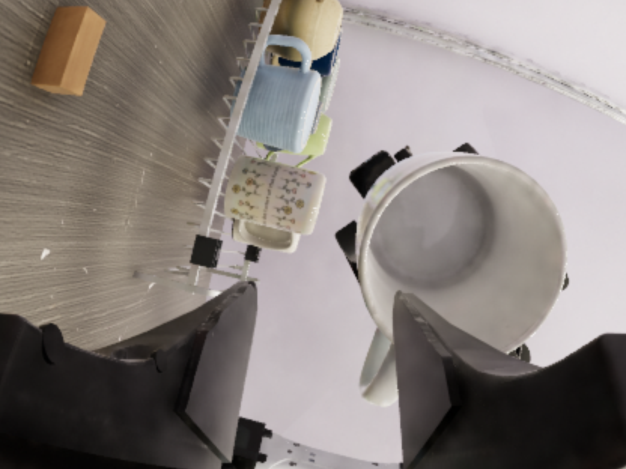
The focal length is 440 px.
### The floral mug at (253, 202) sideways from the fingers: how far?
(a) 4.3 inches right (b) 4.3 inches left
b

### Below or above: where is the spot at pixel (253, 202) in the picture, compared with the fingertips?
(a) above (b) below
a

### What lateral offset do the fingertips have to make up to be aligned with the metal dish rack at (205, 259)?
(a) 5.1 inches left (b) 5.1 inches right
a

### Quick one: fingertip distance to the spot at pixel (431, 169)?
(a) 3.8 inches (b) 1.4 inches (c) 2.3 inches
c

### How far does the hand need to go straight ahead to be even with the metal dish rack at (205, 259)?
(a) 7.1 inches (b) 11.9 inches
a

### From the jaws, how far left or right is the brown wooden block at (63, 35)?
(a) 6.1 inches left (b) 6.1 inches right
a

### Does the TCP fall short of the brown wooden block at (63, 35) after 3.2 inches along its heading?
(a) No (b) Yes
b

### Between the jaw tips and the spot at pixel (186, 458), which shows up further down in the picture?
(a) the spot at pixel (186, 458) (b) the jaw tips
a

